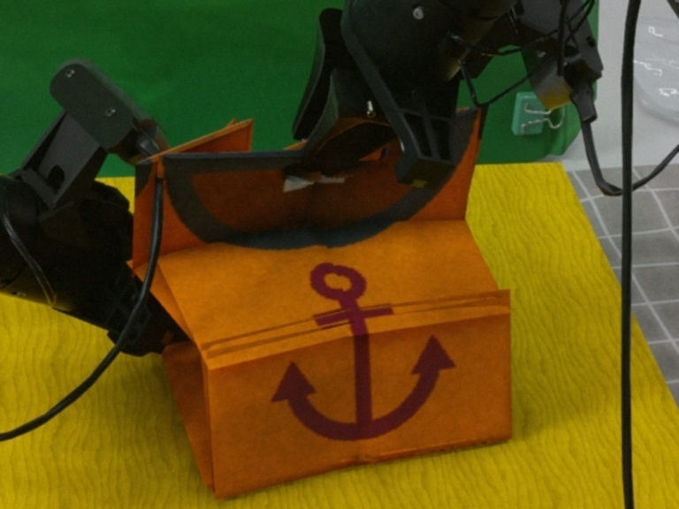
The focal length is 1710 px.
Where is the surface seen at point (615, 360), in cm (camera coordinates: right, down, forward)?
(15.1, 5.8, 93.7)

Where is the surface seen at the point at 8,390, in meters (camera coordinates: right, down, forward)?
(-0.171, 0.070, 0.885)

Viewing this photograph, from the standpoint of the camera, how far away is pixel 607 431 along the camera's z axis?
34.98 inches

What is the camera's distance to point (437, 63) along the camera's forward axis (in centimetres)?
76.3

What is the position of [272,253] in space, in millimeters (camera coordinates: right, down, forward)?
(-33, -1, 850)

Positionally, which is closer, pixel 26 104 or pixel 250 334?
pixel 250 334

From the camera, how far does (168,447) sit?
33.77 inches

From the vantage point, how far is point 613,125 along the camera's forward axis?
1.301 m

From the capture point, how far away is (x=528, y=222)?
1.039 m

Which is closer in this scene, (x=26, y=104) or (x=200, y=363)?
(x=200, y=363)

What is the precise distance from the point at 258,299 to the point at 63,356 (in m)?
0.139

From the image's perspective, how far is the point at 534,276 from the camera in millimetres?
995

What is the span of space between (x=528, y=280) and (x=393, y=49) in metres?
0.268

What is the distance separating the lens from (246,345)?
0.807 meters

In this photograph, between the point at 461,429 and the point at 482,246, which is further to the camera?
the point at 482,246

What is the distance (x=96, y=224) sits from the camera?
85.8 centimetres

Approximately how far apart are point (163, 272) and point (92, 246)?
4.3cm

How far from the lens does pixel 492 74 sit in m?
1.194

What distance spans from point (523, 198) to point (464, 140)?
0.210 m

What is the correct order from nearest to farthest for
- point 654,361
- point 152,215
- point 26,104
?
point 152,215
point 654,361
point 26,104

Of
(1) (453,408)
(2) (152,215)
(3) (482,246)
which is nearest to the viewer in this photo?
(2) (152,215)

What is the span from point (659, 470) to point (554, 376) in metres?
0.084

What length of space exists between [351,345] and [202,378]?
99mm
